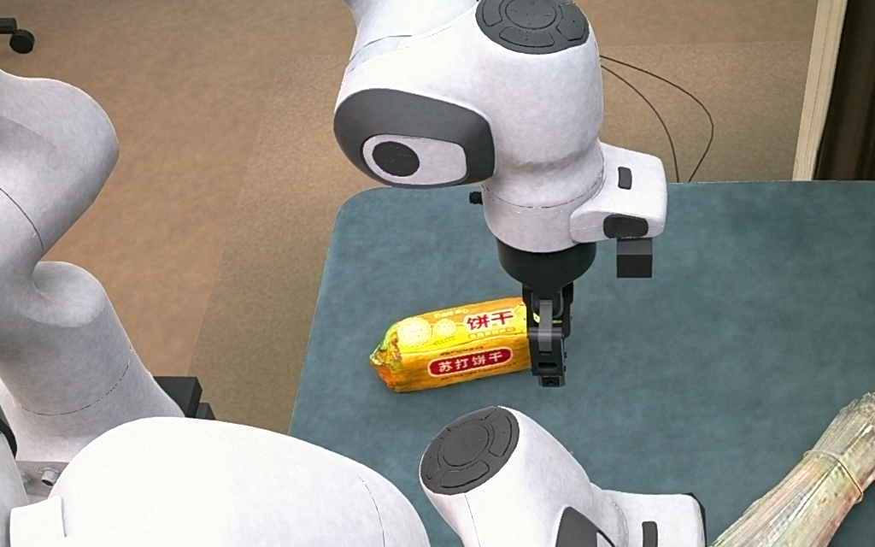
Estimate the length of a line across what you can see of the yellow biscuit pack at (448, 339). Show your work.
Physical span ~ 7.2 cm
Edges: (443, 310), (457, 381)
Span in the image = sqrt((457 - 443)**2 + (381 - 310)**2) = 72 px
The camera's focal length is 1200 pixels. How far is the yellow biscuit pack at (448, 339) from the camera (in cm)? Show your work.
Distance = focal length * physical span / span in the image = 1200 * 7.2 / 72 = 120.0 cm
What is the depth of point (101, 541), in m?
0.416
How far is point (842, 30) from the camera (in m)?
1.598
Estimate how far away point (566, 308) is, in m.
0.925
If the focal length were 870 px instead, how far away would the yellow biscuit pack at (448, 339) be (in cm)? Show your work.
Distance = focal length * physical span / span in the image = 870 * 7.2 / 72 = 87.0 cm
